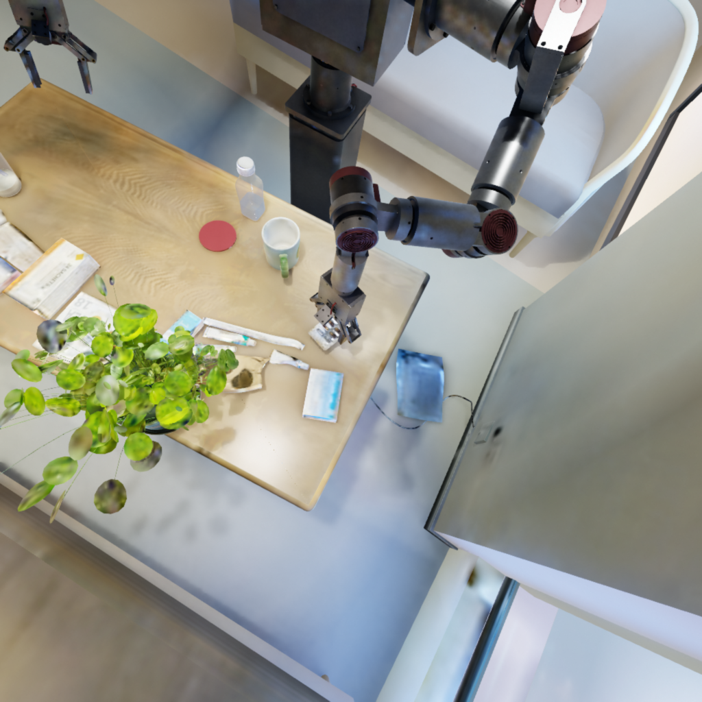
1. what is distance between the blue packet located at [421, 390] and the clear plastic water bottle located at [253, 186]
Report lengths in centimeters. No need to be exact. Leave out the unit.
105
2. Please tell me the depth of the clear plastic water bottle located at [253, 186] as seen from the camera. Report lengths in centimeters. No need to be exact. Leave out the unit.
89
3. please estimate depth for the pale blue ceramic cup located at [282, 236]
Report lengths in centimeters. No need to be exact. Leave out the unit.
95
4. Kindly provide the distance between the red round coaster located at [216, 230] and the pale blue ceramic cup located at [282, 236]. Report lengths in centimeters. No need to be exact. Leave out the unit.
17
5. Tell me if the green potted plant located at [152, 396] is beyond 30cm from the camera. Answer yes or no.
Yes
